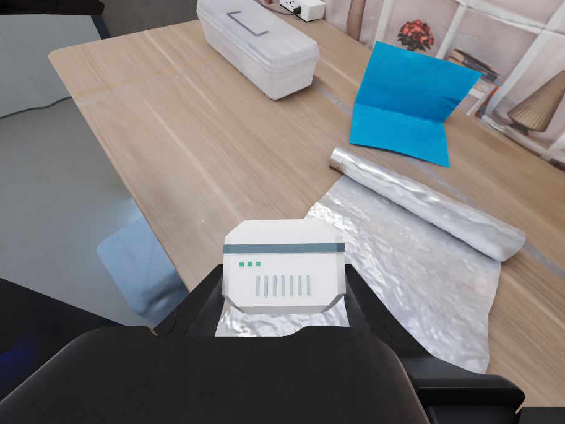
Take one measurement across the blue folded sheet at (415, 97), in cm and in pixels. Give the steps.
Real size ≈ 19.9 cm
Edges: (400, 152), (427, 55)
Apparent size = sqrt((427 - 400)^2 + (152 - 55)^2) = 101 px
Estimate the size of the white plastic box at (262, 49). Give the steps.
Real size ≈ 31.9 cm
Edges: (197, 5), (311, 82)
Apparent size = sqrt((311 - 197)^2 + (82 - 5)^2) = 138 px
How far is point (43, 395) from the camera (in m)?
0.025
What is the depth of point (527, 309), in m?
0.408
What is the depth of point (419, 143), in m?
0.584
